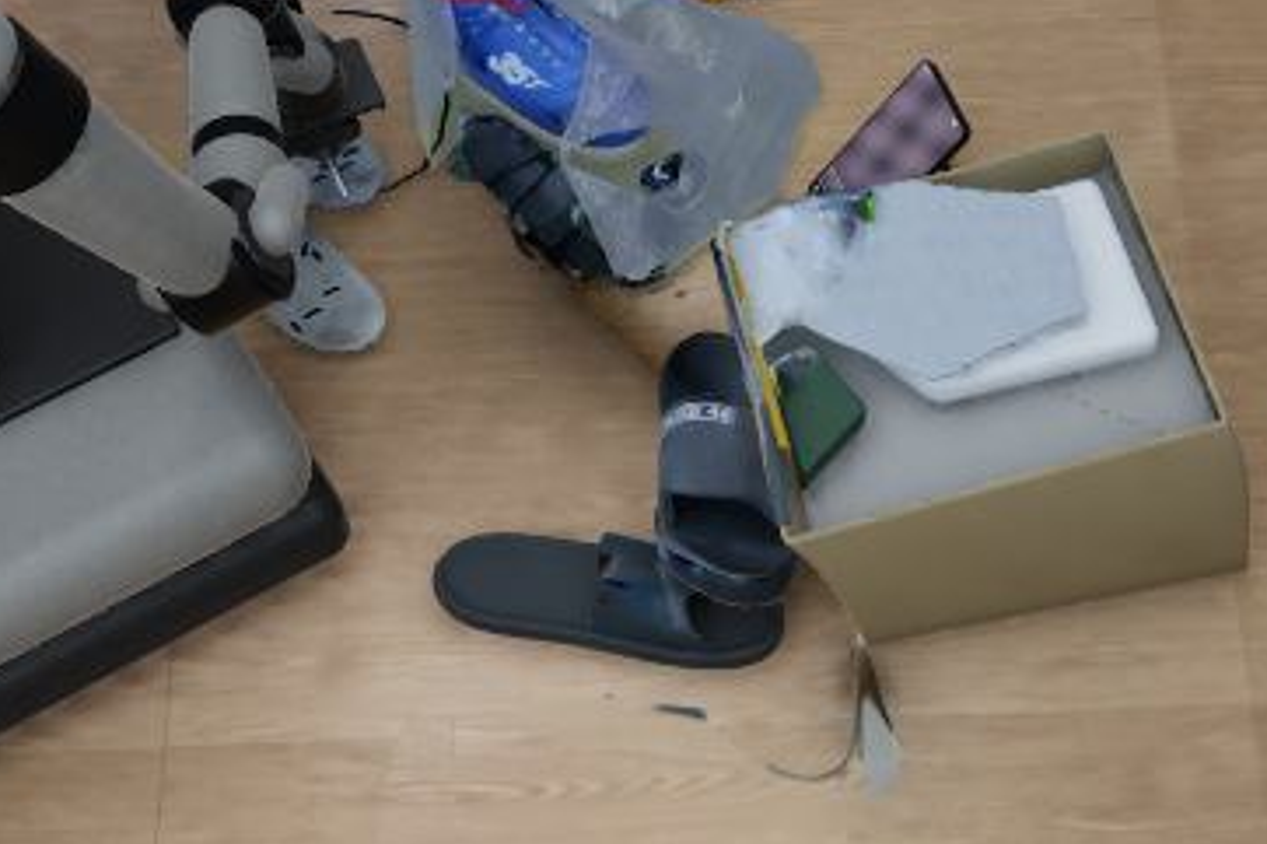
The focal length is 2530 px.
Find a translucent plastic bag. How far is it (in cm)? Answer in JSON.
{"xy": [715, 103], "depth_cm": 212.3}
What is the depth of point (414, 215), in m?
2.118
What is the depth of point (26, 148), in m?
1.423
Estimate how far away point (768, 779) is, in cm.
186.1
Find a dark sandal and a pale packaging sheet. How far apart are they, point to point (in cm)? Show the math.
Dark sandal: at (631, 600), depth ≈ 186.9 cm
Pale packaging sheet: at (967, 274), depth ≈ 182.8 cm
Difference in the image plane ≈ 34.0 cm
Depth difference = 186.9 - 182.8 = 4.1 cm
Total distance = sqrt(difference in the image plane^2 + depth difference^2) = sqrt(34.0^2 + 4.1^2) = 34.2 cm
